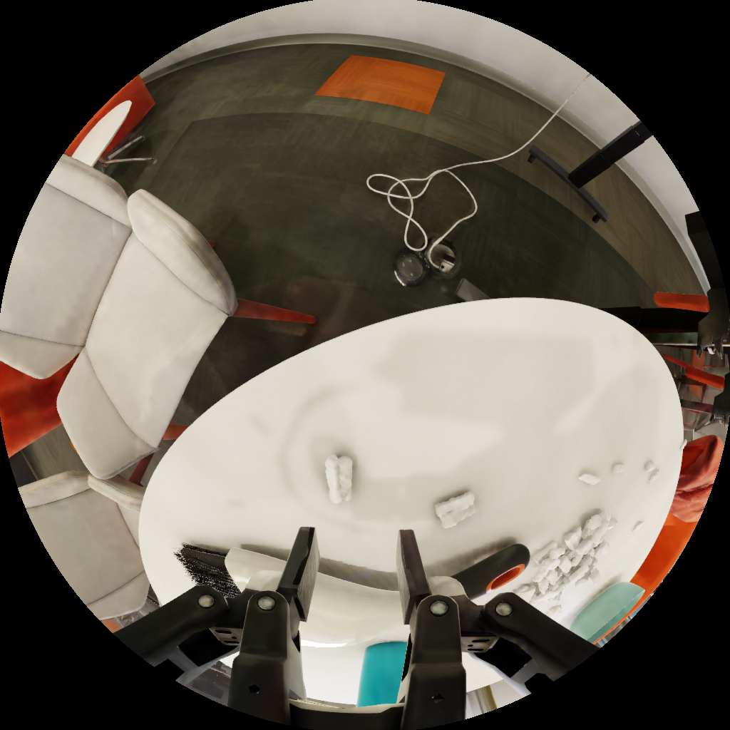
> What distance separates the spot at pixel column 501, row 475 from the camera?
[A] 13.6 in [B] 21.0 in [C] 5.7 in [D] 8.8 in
[C] 5.7 in
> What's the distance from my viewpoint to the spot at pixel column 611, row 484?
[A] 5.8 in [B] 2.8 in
[A] 5.8 in
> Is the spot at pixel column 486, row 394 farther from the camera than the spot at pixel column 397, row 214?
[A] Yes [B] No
[B] No
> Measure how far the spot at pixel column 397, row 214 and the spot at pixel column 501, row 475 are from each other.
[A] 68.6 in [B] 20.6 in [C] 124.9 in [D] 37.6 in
[D] 37.6 in
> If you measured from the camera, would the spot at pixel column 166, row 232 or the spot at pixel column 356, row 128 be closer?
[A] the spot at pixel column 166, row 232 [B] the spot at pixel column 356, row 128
[A] the spot at pixel column 166, row 232
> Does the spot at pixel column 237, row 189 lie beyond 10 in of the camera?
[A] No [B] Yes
[B] Yes
